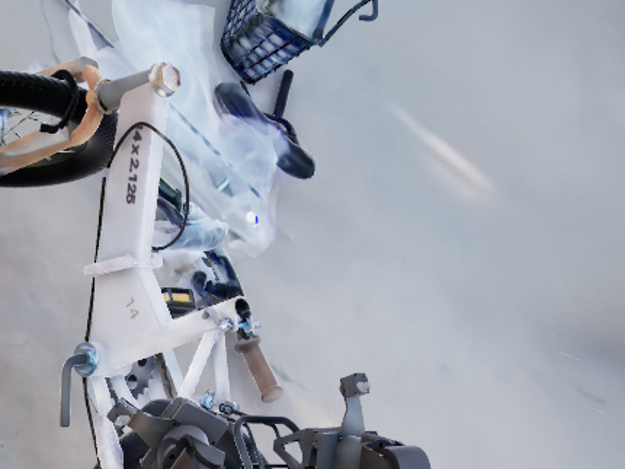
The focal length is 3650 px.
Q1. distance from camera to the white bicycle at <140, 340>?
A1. 461 centimeters

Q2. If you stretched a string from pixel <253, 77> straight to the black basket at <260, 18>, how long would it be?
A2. 12 centimeters

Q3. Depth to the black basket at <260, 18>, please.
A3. 551 centimeters

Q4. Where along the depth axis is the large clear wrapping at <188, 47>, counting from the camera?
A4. 553 centimeters

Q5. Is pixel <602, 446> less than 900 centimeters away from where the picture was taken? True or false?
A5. True

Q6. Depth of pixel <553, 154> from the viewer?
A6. 615 centimeters

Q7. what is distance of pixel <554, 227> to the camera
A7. 602 centimeters

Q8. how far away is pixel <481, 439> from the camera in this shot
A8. 553 centimeters

